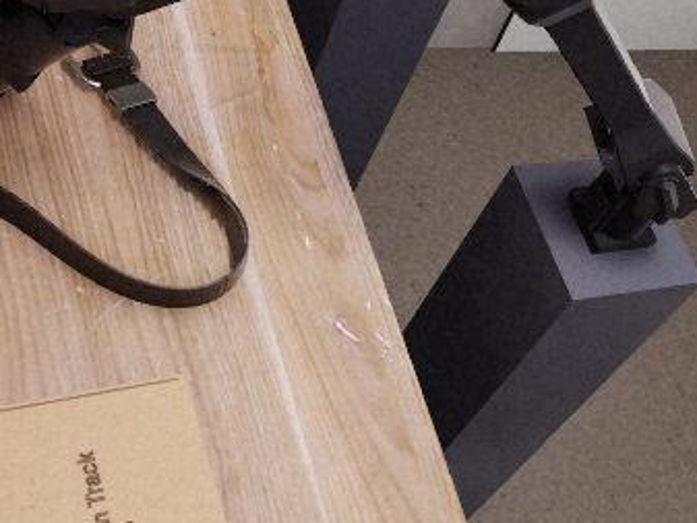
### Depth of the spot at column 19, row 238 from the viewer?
83.4 centimeters

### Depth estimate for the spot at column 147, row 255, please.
85.7 centimeters

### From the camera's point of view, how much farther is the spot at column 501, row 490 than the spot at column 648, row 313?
80.6 centimeters

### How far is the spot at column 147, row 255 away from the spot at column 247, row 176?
11.3 centimeters

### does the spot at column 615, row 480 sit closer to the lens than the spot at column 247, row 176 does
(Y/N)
N

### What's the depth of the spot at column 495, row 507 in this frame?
182.0 centimeters

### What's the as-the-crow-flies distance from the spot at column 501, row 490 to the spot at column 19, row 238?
117.6 centimeters

